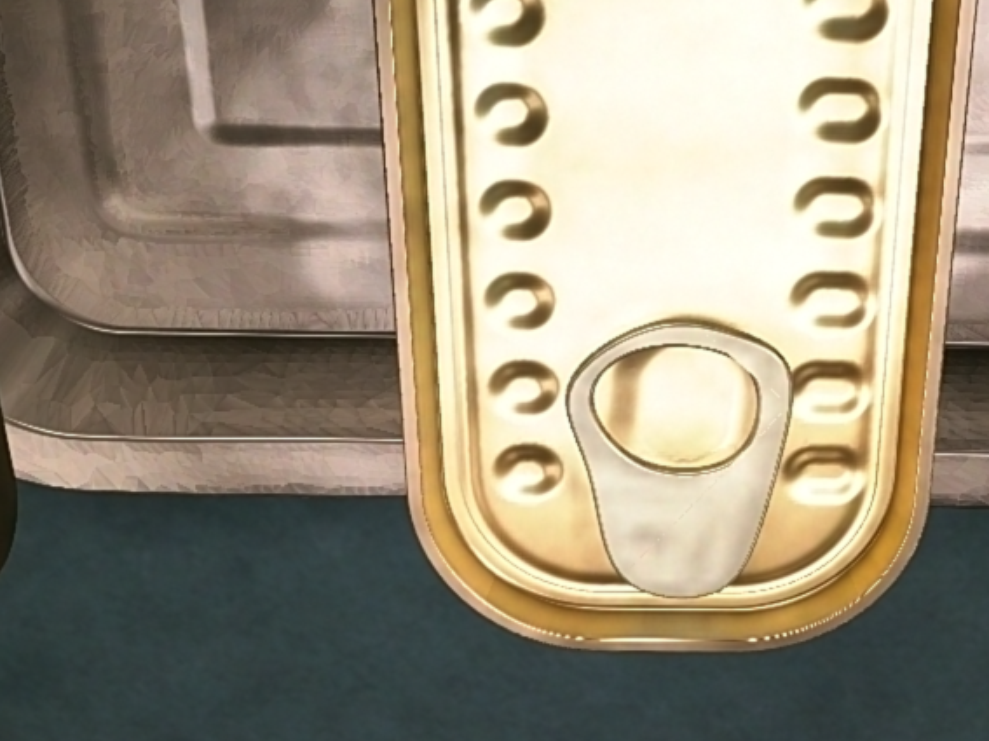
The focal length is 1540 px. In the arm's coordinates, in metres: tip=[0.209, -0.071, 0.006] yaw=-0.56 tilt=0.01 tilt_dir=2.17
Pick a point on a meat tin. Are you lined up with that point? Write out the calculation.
Meat tin: at (722, 112)
Where the gripper would land: (596, 209)
Error right in the picture ≈ 0.012 m
Error up in the picture ≈ 0.010 m
Picture right, in the arm's axes = (cos(yaw), sin(yaw)) = (cos(-0.56), sin(-0.56)) = (0.847, -0.531)
Picture up, in the arm's axes = (-sin(yaw), cos(yaw)) = (0.531, 0.847)
Move = error right * picture right + error up * picture up = 0.012 * (0.847, -0.531) + 0.010 * (0.531, 0.847) = (0.015, 0.002) m
Goal = tip + move = (0.209, -0.071) + (0.015, 0.002) = (0.224, -0.069) m
Distance to move = sqrt(0.015^2 + 0.002^2) = 0.015 m
Lined up (within 0.02 m)? 0.015 < 0.02, so yes
